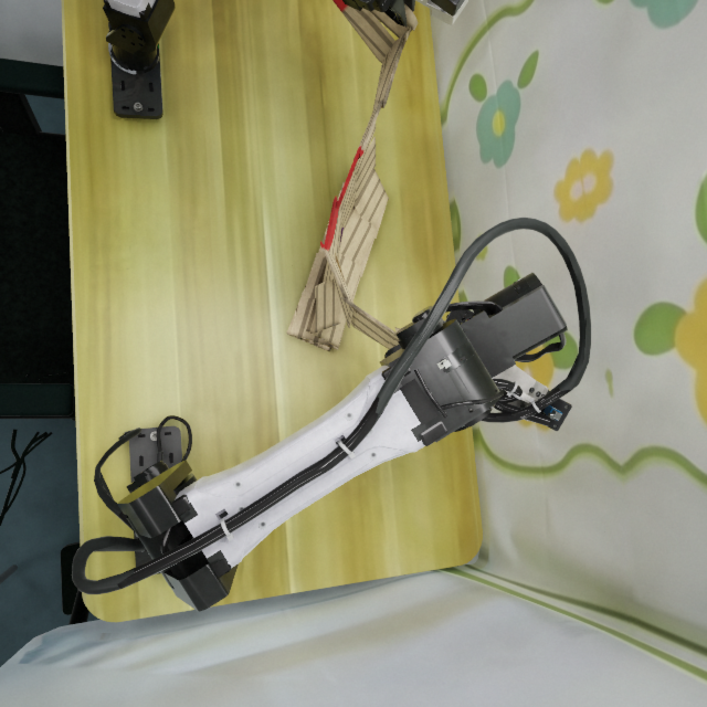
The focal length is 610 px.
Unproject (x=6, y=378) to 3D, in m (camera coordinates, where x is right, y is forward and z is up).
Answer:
(-0.620, 1.085, -0.044)

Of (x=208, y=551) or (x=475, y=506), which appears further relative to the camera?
(x=475, y=506)

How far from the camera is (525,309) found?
1.552 feet

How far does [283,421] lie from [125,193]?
0.415 metres

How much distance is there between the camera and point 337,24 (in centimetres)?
103.7

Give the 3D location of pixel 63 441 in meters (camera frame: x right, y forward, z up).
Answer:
(-0.723, 1.518, -0.219)

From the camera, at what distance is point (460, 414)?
0.434 metres

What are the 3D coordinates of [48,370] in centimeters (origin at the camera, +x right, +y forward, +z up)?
(-55.5, 110.6, -3.1)

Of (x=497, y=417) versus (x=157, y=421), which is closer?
(x=497, y=417)

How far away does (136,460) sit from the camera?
846 mm

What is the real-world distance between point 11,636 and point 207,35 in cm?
139.0

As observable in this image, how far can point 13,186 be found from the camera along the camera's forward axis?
3.696 feet

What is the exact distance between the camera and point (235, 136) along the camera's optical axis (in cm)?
96.5

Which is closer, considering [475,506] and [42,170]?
[475,506]

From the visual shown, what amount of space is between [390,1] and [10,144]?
33.24 inches

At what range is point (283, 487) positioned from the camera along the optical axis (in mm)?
417

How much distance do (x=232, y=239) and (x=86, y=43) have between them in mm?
362

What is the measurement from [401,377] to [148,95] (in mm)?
721

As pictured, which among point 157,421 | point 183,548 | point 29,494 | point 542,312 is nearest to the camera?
point 183,548

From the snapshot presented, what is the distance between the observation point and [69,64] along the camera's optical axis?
90.9 centimetres

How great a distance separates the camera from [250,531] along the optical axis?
42.5 cm

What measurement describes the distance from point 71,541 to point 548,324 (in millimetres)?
1414

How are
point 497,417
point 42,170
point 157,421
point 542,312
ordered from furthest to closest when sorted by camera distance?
point 42,170, point 157,421, point 497,417, point 542,312
